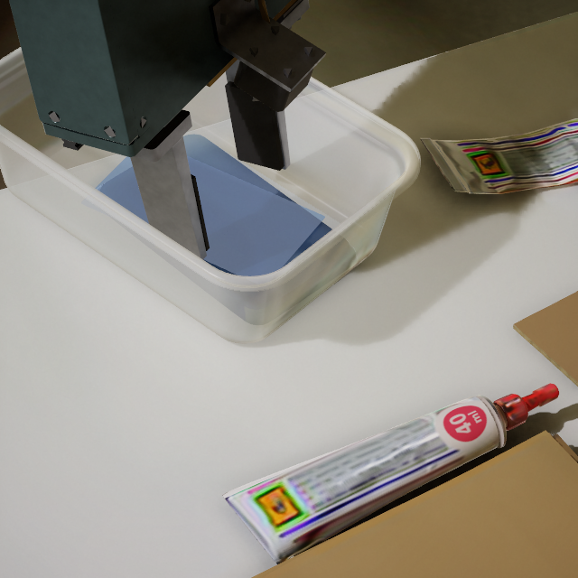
Please compute the straight-line distance between the white glue tube at (304, 501) and pixel (444, 4). Answer in inches. A rough figure will do. Leave out the unit. Answer: 61
Depth to the white glue tube at (304, 501), please. Answer in inches. A rough figure will do. Leave out the unit. Answer: 31
Distance, pixel (256, 74) to pixel (265, 112)? Answer in inches. A rough figure will do. Leave out the unit. Answer: 3
Is it more than 60 inches from the camera to pixel (504, 358)? Answer: no
Can you tell how far pixel (256, 74) is from the camera? Answer in inches. A rough figure will do. Leave out the unit. Answer: 32
200 inches: is pixel (444, 4) farther than that from the camera? Answer: no
What is the depth value of pixel (446, 452)? Answer in inches. A rough figure will do. Leave out the unit. Answer: 31
